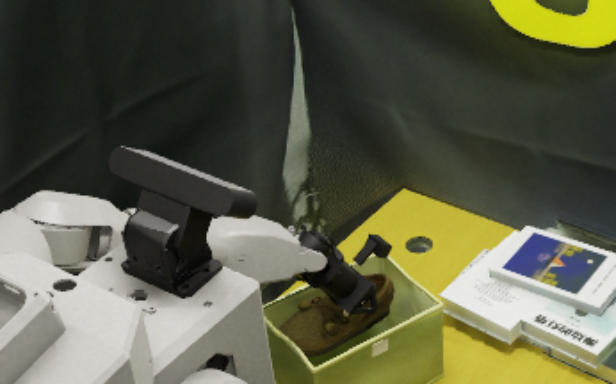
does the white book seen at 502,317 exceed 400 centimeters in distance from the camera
No
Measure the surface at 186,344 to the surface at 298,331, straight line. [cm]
About 96 centimeters
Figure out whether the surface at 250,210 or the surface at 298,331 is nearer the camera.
The surface at 250,210
